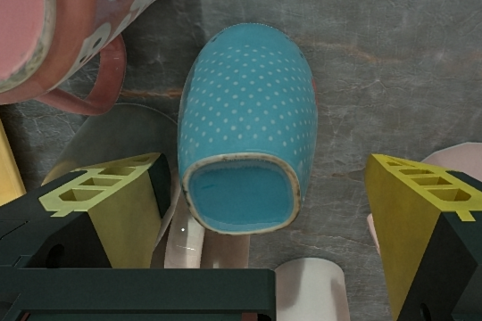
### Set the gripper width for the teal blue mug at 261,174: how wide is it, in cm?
6.3 cm.

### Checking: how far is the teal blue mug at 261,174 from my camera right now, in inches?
5.1 in.

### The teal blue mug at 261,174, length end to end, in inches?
4.4 in.

